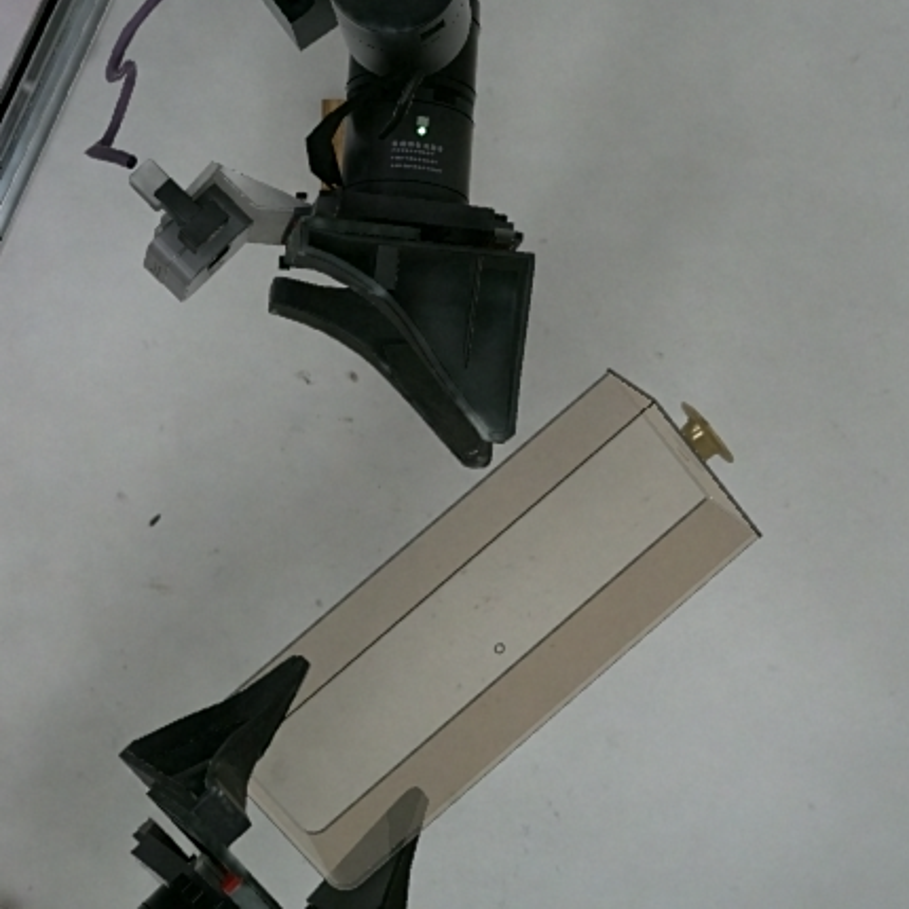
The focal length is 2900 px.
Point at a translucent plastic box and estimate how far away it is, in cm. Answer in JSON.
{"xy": [535, 590], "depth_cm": 115.0}
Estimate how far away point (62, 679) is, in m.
1.584
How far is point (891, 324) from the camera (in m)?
1.636
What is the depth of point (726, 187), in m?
1.642
